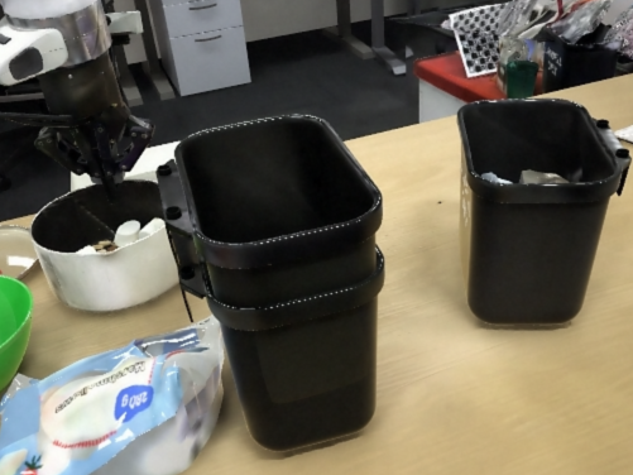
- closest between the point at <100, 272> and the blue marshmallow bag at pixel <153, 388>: the blue marshmallow bag at pixel <153, 388>
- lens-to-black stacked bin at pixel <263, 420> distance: 49 cm
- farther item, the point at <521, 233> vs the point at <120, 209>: the point at <120, 209>
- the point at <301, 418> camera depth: 49 cm
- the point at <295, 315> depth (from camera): 43 cm
